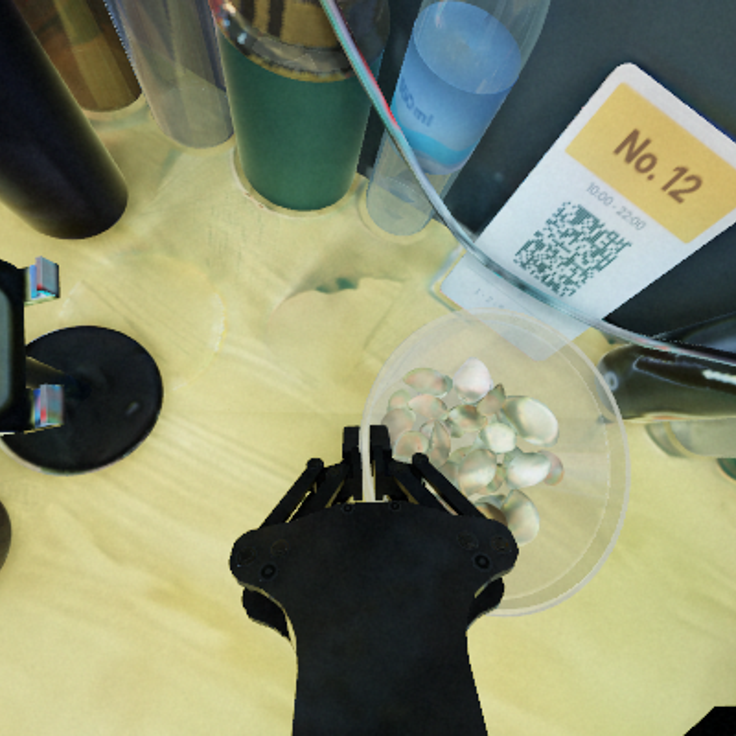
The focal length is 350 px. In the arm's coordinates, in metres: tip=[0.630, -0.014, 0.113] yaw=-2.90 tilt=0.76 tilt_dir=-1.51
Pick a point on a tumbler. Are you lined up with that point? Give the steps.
Tumbler: pixel (10, 89)
Going straight down, the gripper lands at: (341, 434)
Gap right in the picture ≈ -0.162 m
Gap up in the picture ≈ 0.162 m
Picture right, in the arm's axes = (cos(yaw), sin(yaw)) = (cos(-2.90), sin(-2.90)) = (-0.971, -0.239)
Picture up, in the arm's axes = (-sin(yaw), cos(yaw)) = (0.239, -0.971)
Move = gap right × picture right + gap up × picture up = -0.162 × (-0.971, -0.239) + 0.162 × (0.239, -0.971) = (0.196, -0.119) m
Goal = tip + move = (0.630, -0.014) + (0.196, -0.119) = (0.826, -0.133) m
Length of the move = √(0.196² + (-0.119)²) = 0.229 m
Lined up (within 0.02 m)? 0.229 ≥ 0.02, so no
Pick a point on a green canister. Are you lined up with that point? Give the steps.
Green canister: pixel (311, 149)
Going straight down, the gripper lands at: (341, 434)
Gap right in the picture ≈ -0.021 m
Gap up in the picture ≈ 0.184 m
Picture right, in the arm's axes = (cos(yaw), sin(yaw)) = (cos(-2.90), sin(-2.90)) = (-0.971, -0.239)
Picture up, in the arm's axes = (-sin(yaw), cos(yaw)) = (0.239, -0.971)
Move = gap right × picture right + gap up × picture up = -0.021 × (-0.971, -0.239) + 0.184 × (0.239, -0.971) = (0.064, -0.174) m
Goal = tip + move = (0.630, -0.014) + (0.064, -0.174) = (0.694, -0.188) m
Length of the move = √(0.064² + (-0.174)²) = 0.185 m
Lined up (within 0.02 m)? 0.185 ≥ 0.02, so no
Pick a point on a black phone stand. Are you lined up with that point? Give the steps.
Black phone stand: pixel (65, 378)
Going straight down, the gripper lands at: (341, 434)
Gap right in the picture ≈ -0.161 m
Gap up in the picture ≈ 0.038 m
Picture right, in the arm's axes = (cos(yaw), sin(yaw)) = (cos(-2.90), sin(-2.90)) = (-0.971, -0.239)
Picture up, in the arm's axes = (-sin(yaw), cos(yaw)) = (0.239, -0.971)
Move = gap right × picture right + gap up × picture up = -0.161 × (-0.971, -0.239) + 0.038 × (0.239, -0.971) = (0.165, 0.002) m
Goal = tip + move = (0.630, -0.014) + (0.165, 0.002) = (0.795, -0.012) m
Length of the move = √(0.165² + 0.002²) = 0.165 m
Lined up (within 0.02 m)? 0.165 ≥ 0.02, so no
